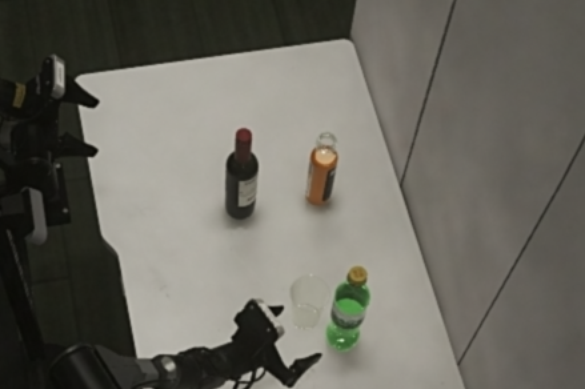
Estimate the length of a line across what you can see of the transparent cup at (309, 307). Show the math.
Actual size ≈ 10.3 cm
Endpoints: (309, 274), (309, 328)
Size in pixels = 328 - 274 = 54 px
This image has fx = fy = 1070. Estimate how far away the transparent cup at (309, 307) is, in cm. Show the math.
Distance = focal length · actual size / size in pixels = 1070 · 10.3 / 54 = 204.1 cm
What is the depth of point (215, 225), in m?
2.09
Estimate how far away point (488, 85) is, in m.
1.62
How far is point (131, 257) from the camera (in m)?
2.04
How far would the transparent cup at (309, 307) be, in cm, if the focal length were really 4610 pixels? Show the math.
Distance = focal length · actual size / size in pixels = 4610 · 10.3 / 54 = 879.3 cm
